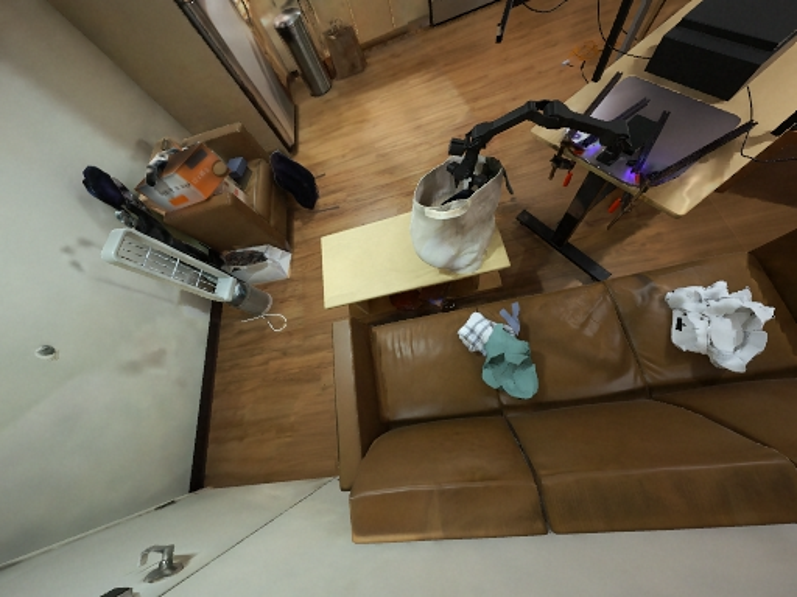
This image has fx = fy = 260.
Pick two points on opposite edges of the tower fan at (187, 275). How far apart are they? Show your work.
True size ≈ 19.9 cm
Endpoints: (182, 289), (194, 258)
Apparent size = sqrt((194 - 182)^2 + (289 - 258)^2) = 33 px
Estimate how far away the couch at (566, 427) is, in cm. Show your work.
True size ≈ 92.6 cm
Endpoints: (560, 289), (572, 534)
Apparent size = sqrt((572 - 560)^2 + (534 - 289)^2) = 245 px
Depth = focal length * true size / apparent size = 260 * 92.6 / 245 = 98.3 cm
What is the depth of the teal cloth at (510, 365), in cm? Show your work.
True size ≈ 26.1 cm
Endpoints: (510, 335), (510, 396)
Apparent size = 396 - 335 = 61 px
Depth = focal length * true size / apparent size = 260 * 26.1 / 61 = 111.2 cm
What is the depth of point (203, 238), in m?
1.995
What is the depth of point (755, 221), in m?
1.555
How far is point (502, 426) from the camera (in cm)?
105.1
